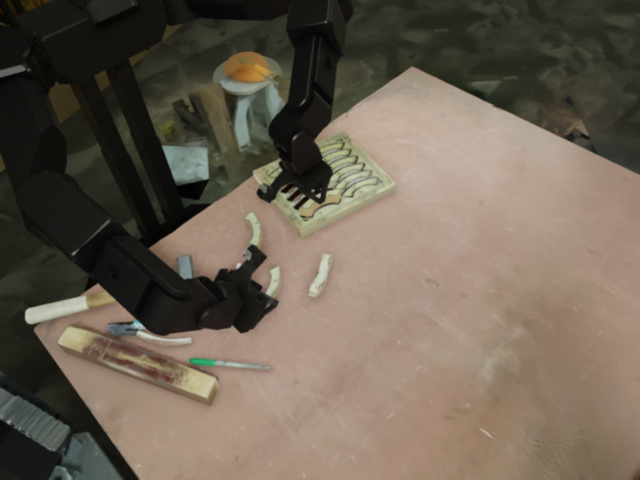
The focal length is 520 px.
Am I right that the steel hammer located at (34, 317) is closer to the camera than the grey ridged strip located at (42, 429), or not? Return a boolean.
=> false
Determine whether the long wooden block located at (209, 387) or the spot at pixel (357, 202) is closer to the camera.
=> long wooden block located at (209, 387)
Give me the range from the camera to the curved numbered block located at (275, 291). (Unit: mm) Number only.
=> 962
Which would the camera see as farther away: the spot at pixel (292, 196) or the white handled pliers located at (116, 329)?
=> spot at pixel (292, 196)
